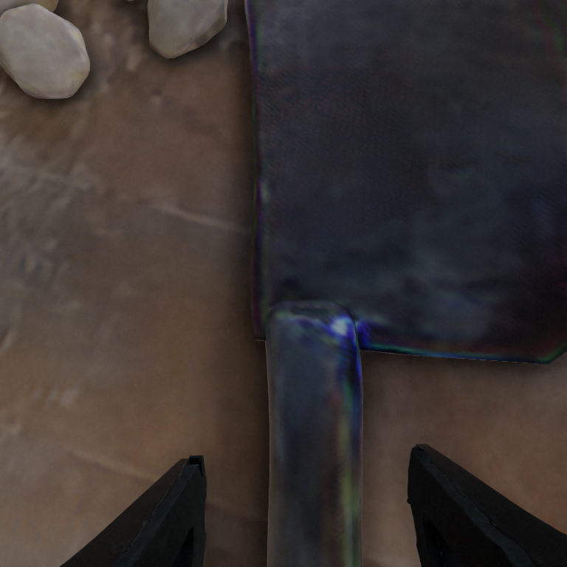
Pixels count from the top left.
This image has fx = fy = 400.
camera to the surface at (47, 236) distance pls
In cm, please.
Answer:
13.3 centimeters.
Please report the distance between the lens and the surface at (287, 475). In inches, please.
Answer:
3.7 inches.
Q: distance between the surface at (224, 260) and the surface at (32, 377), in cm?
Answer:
6.9 centimeters.
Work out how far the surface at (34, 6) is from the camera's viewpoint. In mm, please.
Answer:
129 millimeters.
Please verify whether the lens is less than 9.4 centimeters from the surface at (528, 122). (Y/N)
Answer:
N.
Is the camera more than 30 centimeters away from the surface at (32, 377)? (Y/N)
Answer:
N.
